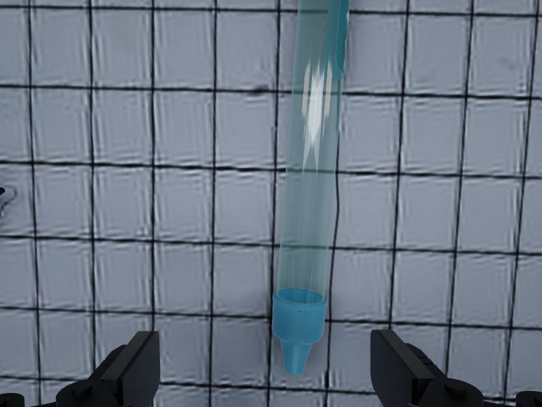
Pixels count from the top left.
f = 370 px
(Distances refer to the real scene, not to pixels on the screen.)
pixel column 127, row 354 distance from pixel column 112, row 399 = 3 centimeters.
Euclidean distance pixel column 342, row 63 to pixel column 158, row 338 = 17 centimeters.
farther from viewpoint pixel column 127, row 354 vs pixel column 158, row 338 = Pixel column 158, row 338.
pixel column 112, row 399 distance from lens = 9 centimeters.
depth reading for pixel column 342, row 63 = 21 centimeters.
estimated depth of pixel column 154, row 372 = 13 centimeters.
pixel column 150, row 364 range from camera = 13 centimeters.
